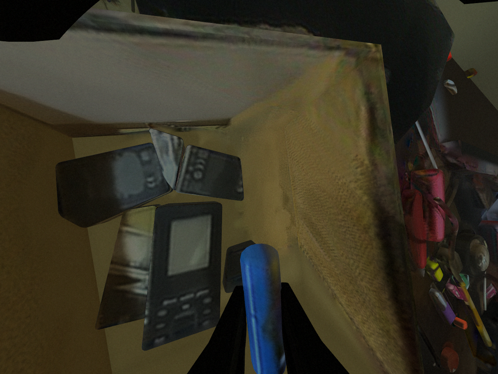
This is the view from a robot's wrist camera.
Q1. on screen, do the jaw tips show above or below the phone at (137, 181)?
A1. In the image, the jaw tips are below the phone at (137, 181).

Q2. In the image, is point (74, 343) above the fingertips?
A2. No.

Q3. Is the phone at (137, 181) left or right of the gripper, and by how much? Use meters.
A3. Maybe 0.089 m to the left.

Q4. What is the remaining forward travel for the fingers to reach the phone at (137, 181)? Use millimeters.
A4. Estimated 49 mm.

